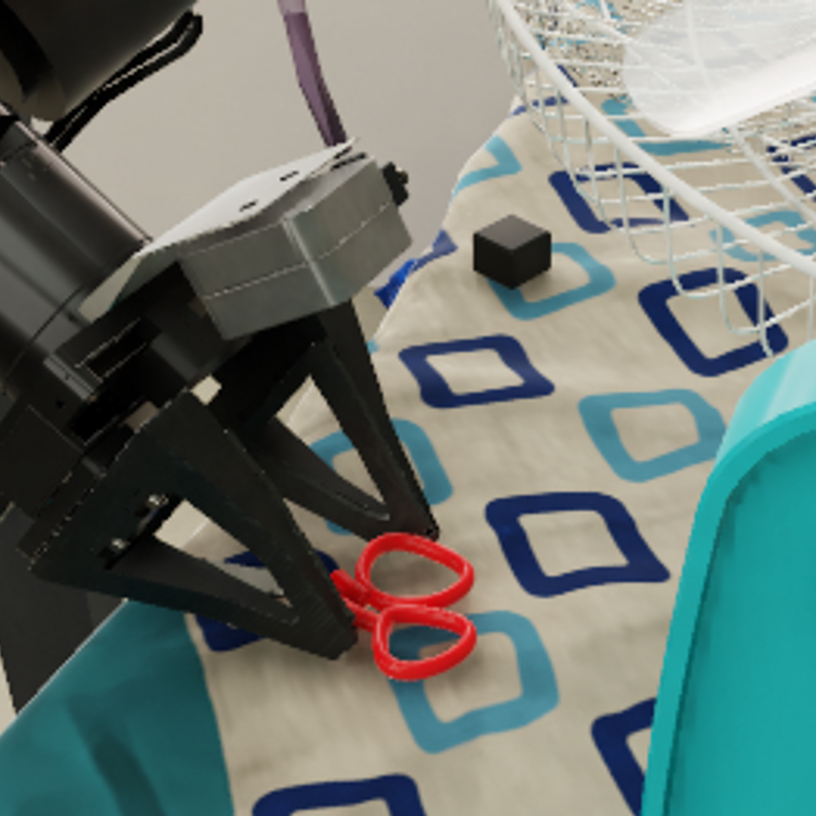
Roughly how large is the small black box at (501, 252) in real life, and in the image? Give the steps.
Physical span ~ 2.8 cm
Endpoints: (474, 252), (550, 252)
Apparent span = 550 - 474 = 76 px
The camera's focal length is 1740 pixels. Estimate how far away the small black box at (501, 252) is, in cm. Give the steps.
Depth = focal length * physical span / apparent span = 1740 * 2.8 / 76 = 64.1 cm
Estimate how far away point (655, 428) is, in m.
0.58
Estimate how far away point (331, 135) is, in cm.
44.2
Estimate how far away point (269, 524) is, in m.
0.44
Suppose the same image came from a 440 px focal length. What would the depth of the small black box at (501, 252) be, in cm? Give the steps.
Depth = focal length * physical span / apparent span = 440 * 2.8 / 76 = 16.2 cm
